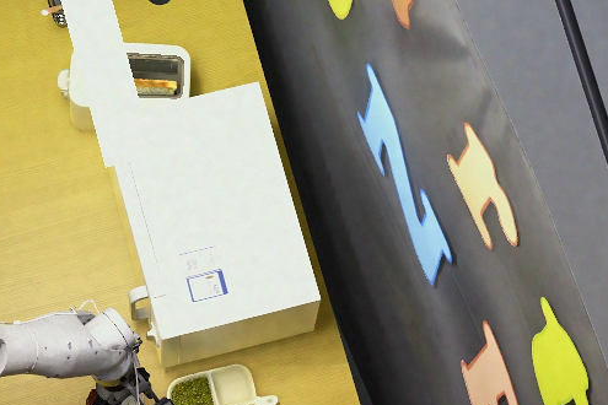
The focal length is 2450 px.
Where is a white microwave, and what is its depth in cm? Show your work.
Position in the image: (178, 200)
Opposite edges: (173, 101), (236, 349)
Apparent size = √((236 − 173)² + (349 − 101)²) = 256 px
Actual size ≈ 46.9 cm
Distance = focal length × actual size ÷ apparent size = 2450 × 46.9 ÷ 256 = 448.8 cm
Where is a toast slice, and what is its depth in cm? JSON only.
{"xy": [171, 88], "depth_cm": 452.7}
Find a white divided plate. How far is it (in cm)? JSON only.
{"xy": [235, 387], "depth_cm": 457.1}
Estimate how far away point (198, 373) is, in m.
4.557
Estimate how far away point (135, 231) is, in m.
4.379
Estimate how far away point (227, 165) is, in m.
4.422
